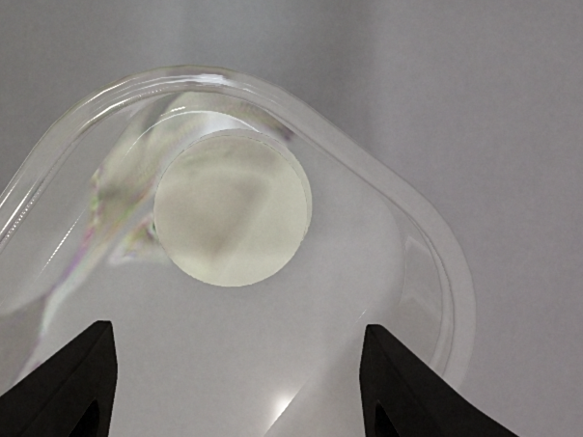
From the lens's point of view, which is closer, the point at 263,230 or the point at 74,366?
the point at 74,366

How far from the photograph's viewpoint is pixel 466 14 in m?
0.158

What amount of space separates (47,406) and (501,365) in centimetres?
14.1

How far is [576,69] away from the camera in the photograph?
164 mm

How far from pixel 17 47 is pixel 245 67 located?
60 mm

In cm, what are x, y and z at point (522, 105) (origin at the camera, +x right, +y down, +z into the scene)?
(6.3, -3.1, 16.4)

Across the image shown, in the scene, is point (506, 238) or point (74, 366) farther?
point (506, 238)

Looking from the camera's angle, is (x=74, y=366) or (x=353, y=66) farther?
(x=353, y=66)

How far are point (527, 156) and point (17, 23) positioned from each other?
142 millimetres

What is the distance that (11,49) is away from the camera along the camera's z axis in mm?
150

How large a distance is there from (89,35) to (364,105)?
0.247ft

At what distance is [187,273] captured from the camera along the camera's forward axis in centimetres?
15.8

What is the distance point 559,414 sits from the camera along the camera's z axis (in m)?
0.185

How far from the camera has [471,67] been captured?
0.528ft

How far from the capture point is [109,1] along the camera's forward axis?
14.9 cm

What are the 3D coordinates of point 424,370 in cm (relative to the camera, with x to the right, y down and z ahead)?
(2.0, 2.4, 9.3)

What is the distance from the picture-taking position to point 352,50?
0.157m

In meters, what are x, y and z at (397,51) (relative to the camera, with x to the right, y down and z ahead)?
(0.028, -0.045, 0.158)

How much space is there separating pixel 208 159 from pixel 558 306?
0.364ft

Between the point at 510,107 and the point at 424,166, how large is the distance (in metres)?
0.028

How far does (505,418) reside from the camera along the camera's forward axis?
0.602 ft
